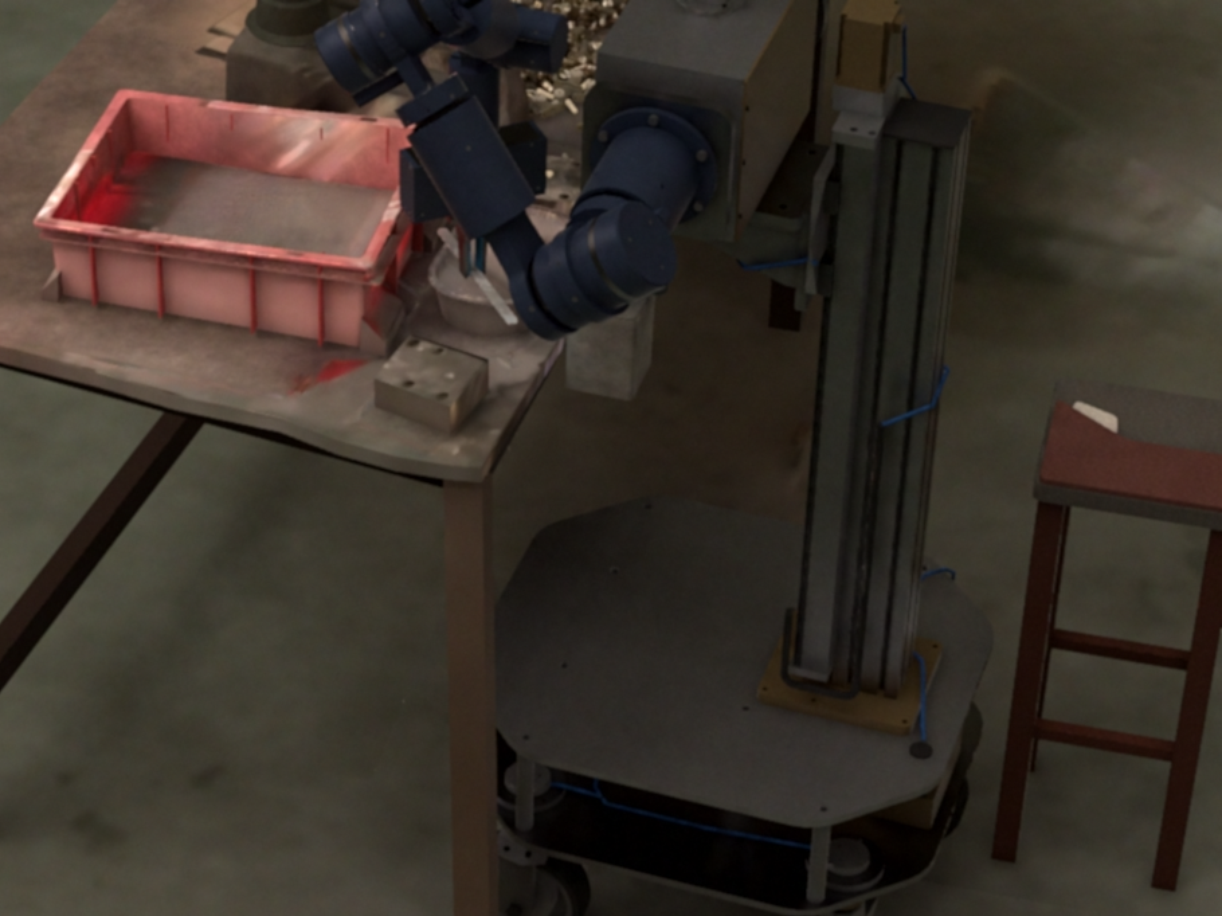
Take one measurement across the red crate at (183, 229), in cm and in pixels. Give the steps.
Physical size ≈ 44.7 cm
Edges: (56, 187), (436, 244)
Apparent size = √((436 - 56)² + (244 - 187)²) = 384 px
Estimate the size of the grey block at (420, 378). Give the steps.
Physical size ≈ 11.3 cm
Edges: (384, 365), (479, 401)
Apparent size = √((479 - 384)² + (401 - 365)²) = 102 px
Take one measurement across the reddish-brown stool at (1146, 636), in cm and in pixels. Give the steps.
Physical size ≈ 23.8 cm
Edges: (1022, 622), (1217, 645)
Apparent size = √((1217 - 1022)² + (645 - 622)²) = 196 px
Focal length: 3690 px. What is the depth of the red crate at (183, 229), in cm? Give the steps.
Distance = focal length · physical size / apparent size = 3690 · 44.7 / 384 = 429.5 cm
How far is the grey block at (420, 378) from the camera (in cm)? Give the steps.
Distance = focal length · physical size / apparent size = 3690 · 11.3 / 102 = 408.8 cm
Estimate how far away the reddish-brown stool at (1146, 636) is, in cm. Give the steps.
Distance = focal length · physical size / apparent size = 3690 · 23.8 / 196 = 448.1 cm
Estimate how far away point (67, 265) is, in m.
4.213
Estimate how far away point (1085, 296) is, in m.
5.804
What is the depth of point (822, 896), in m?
4.341
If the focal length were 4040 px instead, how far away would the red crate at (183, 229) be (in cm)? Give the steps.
Distance = focal length · physical size / apparent size = 4040 · 44.7 / 384 = 470.3 cm
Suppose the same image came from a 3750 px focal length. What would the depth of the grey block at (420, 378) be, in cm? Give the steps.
Distance = focal length · physical size / apparent size = 3750 · 11.3 / 102 = 415.4 cm
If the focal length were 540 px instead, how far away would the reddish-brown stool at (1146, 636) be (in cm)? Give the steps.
Distance = focal length · physical size / apparent size = 540 · 23.8 / 196 = 65.6 cm
